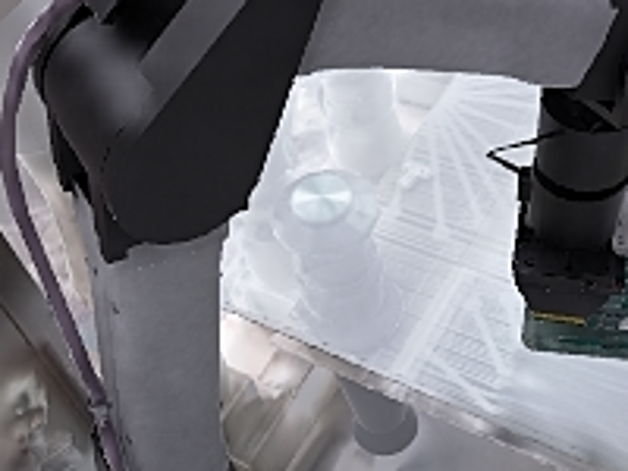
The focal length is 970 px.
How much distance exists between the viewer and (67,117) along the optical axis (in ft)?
1.223

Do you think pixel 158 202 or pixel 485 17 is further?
pixel 485 17

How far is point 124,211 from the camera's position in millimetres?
354

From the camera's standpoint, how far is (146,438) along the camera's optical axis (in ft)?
1.582

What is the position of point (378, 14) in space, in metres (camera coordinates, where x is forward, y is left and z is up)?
(0.384, -0.025, 0.088)

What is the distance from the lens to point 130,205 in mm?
354

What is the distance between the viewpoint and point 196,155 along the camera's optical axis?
356 mm

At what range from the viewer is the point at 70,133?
373 mm

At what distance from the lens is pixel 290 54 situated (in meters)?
0.349

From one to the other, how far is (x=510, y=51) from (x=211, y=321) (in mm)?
185

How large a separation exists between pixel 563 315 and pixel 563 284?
2.59 inches

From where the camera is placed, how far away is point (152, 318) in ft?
1.411

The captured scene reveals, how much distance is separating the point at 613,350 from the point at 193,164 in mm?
437

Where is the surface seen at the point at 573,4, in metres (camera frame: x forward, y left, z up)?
(0.439, -0.116, 0.105)

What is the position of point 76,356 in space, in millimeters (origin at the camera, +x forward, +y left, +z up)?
(464, 114, -57)

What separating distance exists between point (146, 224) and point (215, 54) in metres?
0.073

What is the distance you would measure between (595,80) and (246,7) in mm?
220

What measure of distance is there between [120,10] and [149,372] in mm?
167

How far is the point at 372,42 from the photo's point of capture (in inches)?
15.45
